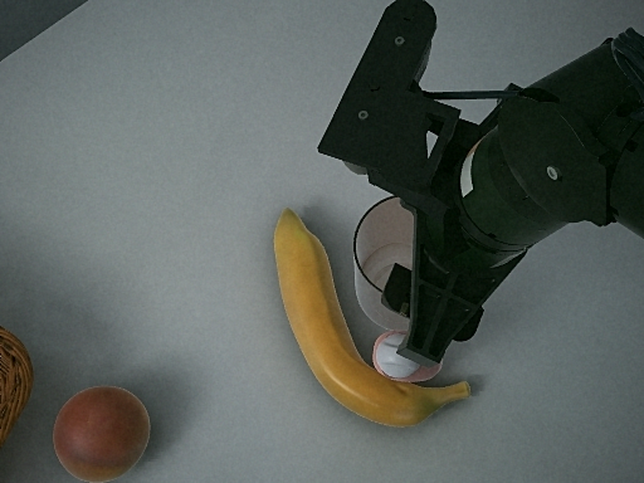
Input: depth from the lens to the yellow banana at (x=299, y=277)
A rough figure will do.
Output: About 82 centimetres.
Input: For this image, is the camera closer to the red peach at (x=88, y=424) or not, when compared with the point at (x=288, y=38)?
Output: yes
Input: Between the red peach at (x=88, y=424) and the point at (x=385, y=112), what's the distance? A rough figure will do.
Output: My estimate is 33 centimetres.
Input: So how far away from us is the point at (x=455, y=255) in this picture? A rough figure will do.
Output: Maybe 58 centimetres.
